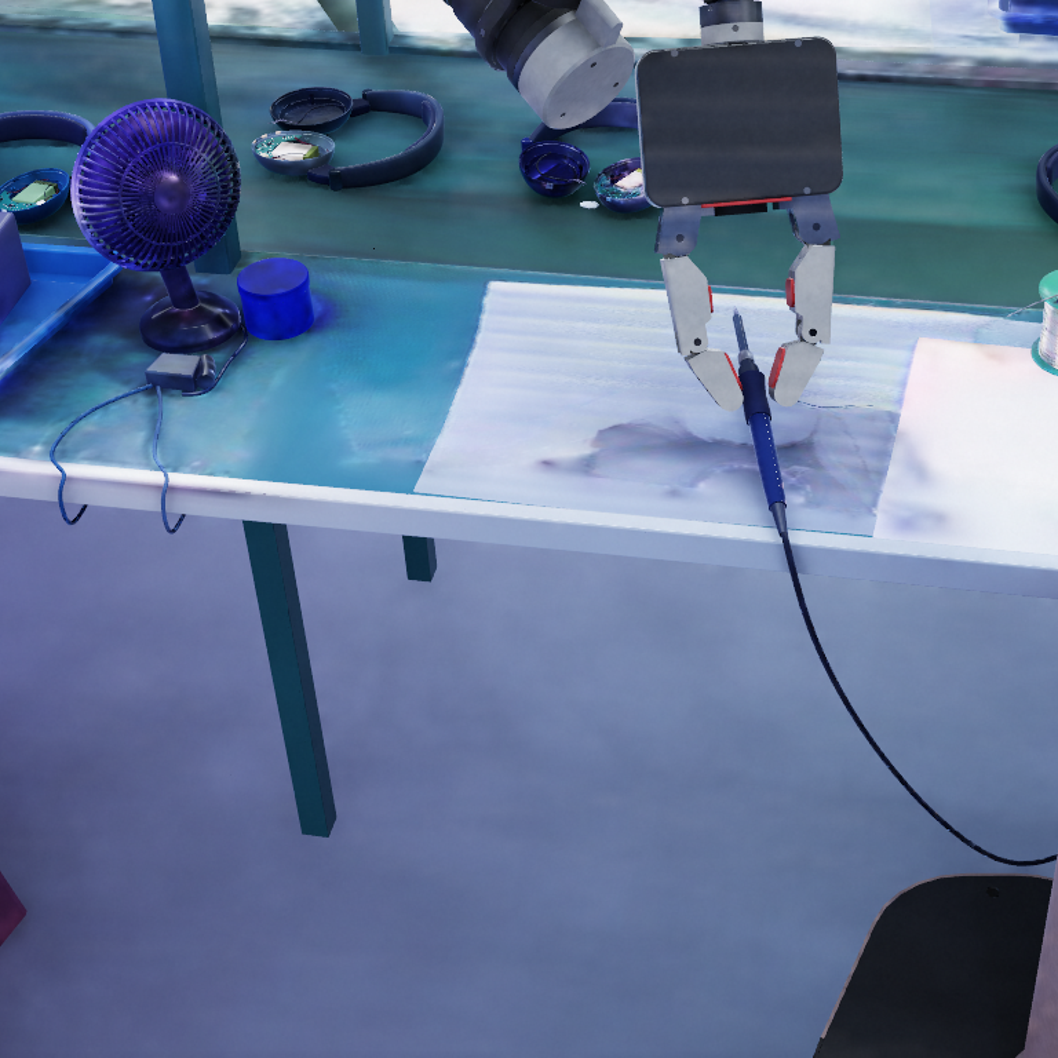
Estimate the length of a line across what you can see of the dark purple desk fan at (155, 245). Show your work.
Real size ≈ 21.1 cm
Endpoints: (155, 99), (155, 349)
Size in the image = 349 - 99 = 250 px
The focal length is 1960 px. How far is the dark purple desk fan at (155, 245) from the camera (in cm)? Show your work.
Distance = focal length · real size / size in the image = 1960 · 21.1 / 250 = 165.4 cm
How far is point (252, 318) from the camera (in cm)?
163.8
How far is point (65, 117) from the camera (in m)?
1.930
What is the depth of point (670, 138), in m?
1.424
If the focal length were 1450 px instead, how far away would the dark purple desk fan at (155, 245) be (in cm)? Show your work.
Distance = focal length · real size / size in the image = 1450 · 21.1 / 250 = 122.4 cm
